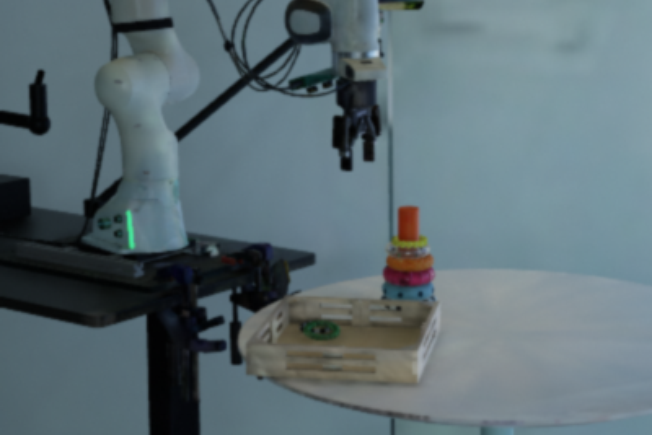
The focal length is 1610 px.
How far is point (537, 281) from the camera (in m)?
3.214
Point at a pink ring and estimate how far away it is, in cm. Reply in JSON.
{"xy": [413, 279], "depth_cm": 295.1}
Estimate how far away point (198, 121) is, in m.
3.784
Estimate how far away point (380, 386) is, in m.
2.558
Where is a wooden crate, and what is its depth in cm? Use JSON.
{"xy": [374, 357], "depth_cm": 269.5}
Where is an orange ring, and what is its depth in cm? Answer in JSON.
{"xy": [422, 264], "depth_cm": 295.5}
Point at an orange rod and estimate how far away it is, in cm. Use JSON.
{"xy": [406, 215], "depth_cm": 295.7}
